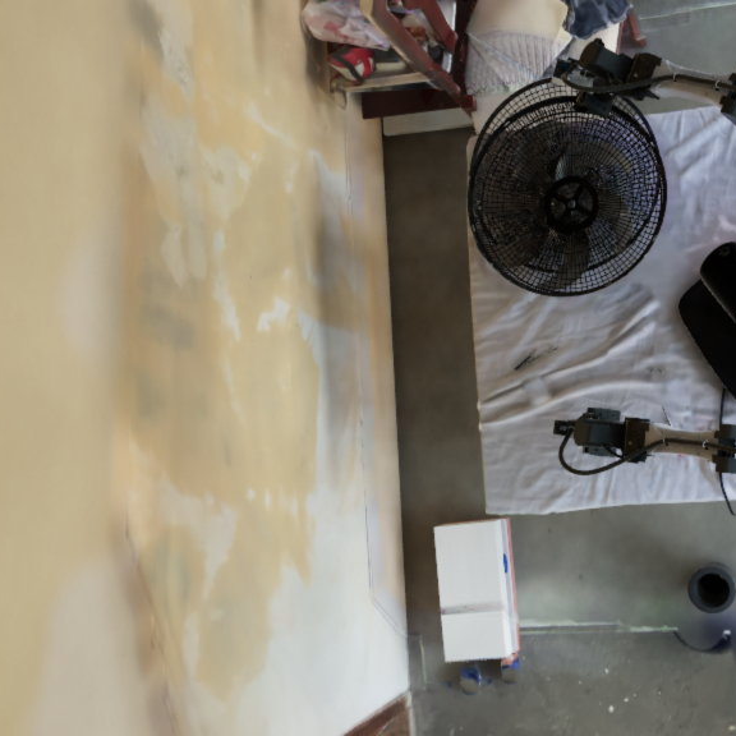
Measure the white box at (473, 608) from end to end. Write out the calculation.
True span ~ 38.5 cm
Endpoints: (466, 522), (478, 660)
Span in pixels = sqrt((478 - 466)**2 + (660 - 522)**2) = 139 px
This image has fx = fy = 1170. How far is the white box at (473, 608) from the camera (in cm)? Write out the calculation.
Depth = focal length * true span / span in pixels = 1170 * 38.5 / 139 = 324.1 cm
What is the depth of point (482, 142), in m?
2.71
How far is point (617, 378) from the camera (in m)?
2.62
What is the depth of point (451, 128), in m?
3.55
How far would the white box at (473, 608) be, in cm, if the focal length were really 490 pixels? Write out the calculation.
Depth = focal length * true span / span in pixels = 490 * 38.5 / 139 = 135.7 cm
